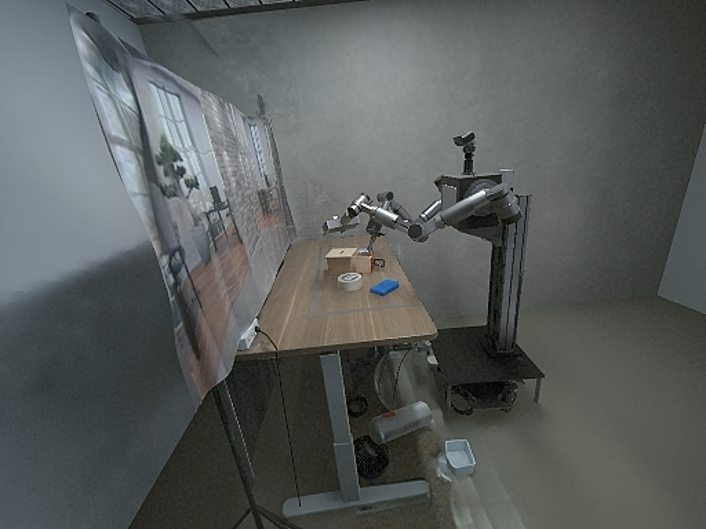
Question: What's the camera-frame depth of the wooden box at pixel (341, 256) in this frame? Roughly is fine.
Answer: 1.5 m

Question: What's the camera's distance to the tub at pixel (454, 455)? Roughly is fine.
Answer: 1.5 m

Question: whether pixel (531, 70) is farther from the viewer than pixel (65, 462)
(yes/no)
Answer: yes

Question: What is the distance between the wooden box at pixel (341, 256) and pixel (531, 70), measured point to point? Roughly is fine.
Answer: 1.9 m

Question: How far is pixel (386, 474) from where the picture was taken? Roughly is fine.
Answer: 1.4 m

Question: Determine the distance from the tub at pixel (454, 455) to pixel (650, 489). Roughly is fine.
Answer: 0.8 m

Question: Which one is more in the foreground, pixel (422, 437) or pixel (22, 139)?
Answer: pixel (22, 139)

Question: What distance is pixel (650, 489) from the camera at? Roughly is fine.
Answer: 1.2 m

